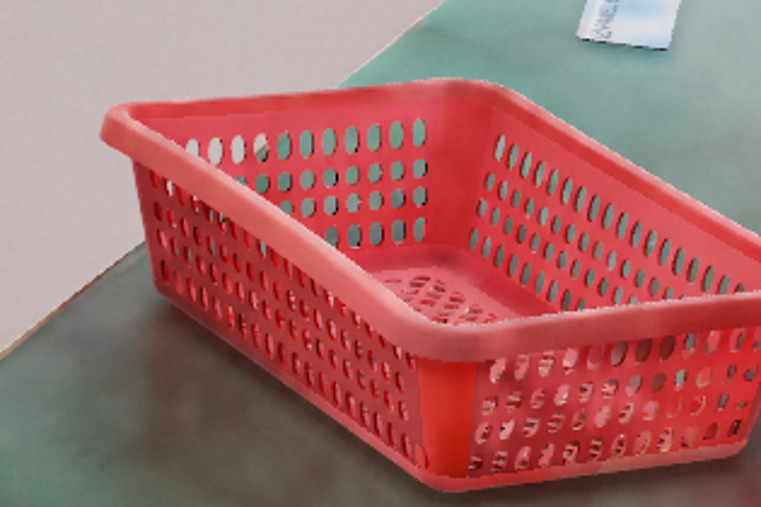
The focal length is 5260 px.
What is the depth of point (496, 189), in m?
1.743
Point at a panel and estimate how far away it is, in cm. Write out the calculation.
Position in the image: (626, 3)
Edges: (584, 10), (673, 21)
Span in pixels = sqrt((673 - 584)**2 + (21 - 10)**2) = 90 px
Actual span ~ 3.5 cm
Depth = focal length * actual span / span in pixels = 5260 * 3.5 / 90 = 204.6 cm
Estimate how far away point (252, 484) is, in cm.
155.1
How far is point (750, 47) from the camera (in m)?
2.064
